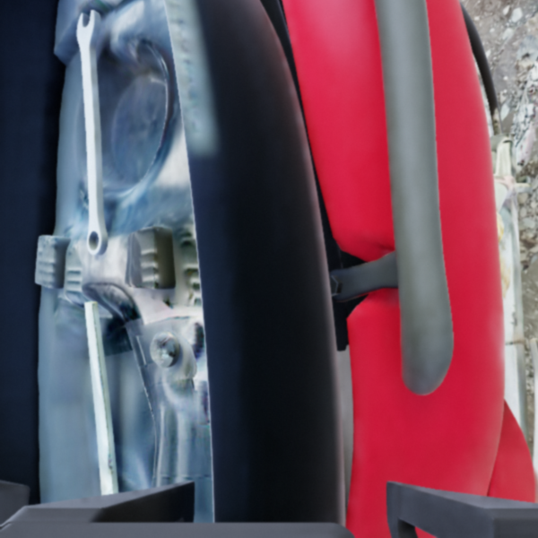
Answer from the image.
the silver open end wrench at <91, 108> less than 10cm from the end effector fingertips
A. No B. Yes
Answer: A.
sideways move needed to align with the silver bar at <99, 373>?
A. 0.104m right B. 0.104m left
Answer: B.
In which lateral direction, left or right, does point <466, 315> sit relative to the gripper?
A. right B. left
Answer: A.
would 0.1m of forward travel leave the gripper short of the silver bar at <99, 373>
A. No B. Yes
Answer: A.
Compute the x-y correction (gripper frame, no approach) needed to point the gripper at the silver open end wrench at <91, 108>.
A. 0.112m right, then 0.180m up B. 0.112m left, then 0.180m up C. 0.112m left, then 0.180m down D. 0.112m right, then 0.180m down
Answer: B.
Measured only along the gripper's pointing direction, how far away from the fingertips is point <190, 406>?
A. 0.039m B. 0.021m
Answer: B.
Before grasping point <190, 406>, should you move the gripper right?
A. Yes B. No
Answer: B.
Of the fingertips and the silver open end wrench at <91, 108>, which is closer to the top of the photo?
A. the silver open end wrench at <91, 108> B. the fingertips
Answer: A.
